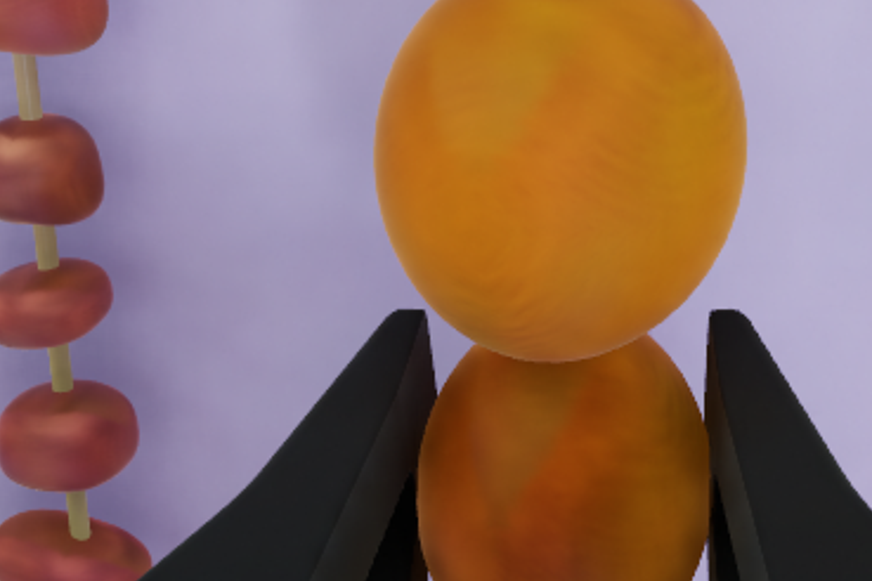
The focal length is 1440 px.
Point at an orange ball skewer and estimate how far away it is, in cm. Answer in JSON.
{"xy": [511, 171], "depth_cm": 9.9}
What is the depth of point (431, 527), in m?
0.121
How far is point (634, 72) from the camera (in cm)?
10.2
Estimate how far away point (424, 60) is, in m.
0.104
